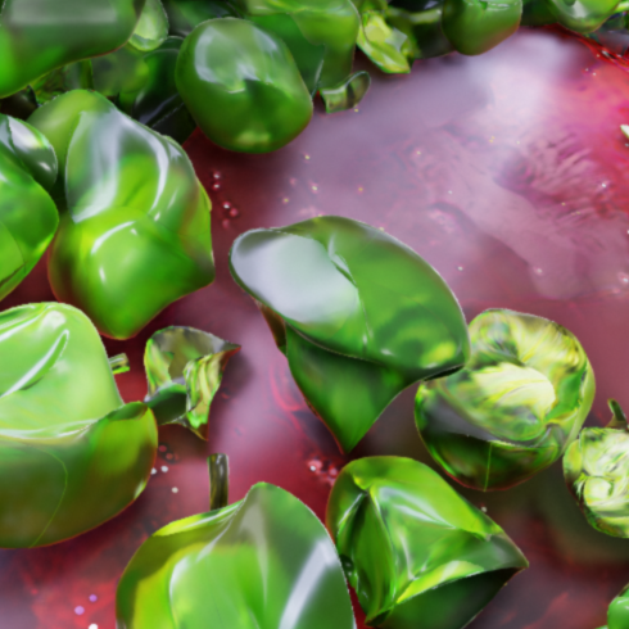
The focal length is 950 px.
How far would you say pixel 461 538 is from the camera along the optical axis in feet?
1.20

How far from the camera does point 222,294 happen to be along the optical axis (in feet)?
1.64

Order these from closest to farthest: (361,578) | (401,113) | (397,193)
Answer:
(361,578) → (397,193) → (401,113)

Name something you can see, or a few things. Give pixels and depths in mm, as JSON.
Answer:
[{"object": "dark green pepper", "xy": [352, 360], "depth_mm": 410}]

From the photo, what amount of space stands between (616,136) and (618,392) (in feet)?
0.90

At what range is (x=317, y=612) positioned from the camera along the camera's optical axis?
0.33 metres

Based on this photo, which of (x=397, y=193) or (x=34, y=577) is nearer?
(x=34, y=577)

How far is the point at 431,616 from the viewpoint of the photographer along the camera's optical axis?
0.40m

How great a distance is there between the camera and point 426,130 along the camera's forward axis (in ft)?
2.18

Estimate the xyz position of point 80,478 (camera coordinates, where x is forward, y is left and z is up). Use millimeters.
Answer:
(355, 88, -61)

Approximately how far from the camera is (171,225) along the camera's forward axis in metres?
0.43

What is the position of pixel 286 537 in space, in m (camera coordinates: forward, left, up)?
(0.346, 0.010, -0.080)

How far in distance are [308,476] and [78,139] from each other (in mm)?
194

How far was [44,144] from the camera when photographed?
423 millimetres

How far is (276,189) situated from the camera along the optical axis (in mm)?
575

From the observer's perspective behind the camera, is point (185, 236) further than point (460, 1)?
No

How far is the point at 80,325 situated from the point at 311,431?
13.3 cm

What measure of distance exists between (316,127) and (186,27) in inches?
4.28
